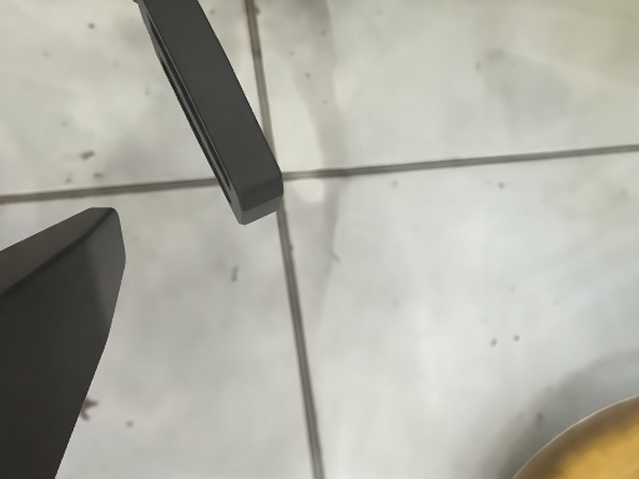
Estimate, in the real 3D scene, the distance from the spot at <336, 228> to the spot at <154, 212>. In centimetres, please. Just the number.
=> 8.9
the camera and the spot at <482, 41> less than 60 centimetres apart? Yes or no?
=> yes
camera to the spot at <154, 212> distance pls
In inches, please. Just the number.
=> 12.6
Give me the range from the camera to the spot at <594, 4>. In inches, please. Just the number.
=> 15.6
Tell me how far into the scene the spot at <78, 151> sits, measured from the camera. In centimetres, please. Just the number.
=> 31.9
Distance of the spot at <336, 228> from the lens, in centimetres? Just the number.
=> 33.8
